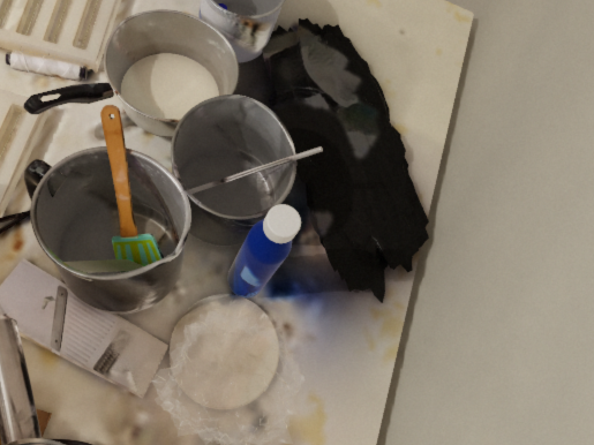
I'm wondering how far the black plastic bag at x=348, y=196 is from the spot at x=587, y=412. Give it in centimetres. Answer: approx. 49.4 cm
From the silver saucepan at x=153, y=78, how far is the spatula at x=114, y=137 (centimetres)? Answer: approx. 24.3 cm
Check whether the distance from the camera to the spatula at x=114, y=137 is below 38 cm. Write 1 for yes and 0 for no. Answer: 0
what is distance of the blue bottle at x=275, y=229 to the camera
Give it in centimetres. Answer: approx. 61.6 cm
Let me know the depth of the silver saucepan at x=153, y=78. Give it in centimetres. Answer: approx. 90.1 cm
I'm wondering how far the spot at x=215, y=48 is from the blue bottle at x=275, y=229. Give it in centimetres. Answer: approx. 39.8 cm
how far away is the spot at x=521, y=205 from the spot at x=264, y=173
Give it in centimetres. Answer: approx. 37.0 cm
